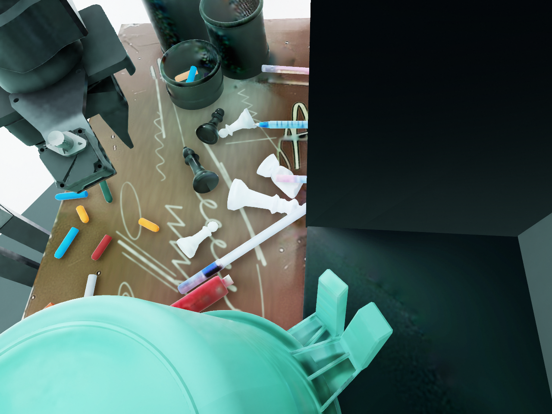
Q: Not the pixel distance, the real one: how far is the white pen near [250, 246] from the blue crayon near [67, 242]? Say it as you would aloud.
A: One hundred sixty-nine millimetres.
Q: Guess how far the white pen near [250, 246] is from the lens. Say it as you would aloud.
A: Three hundred six millimetres.
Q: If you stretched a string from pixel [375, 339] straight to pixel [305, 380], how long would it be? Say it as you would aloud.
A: Seventy-six millimetres.
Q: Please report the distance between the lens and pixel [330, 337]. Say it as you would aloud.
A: Two hundred forty-four millimetres.
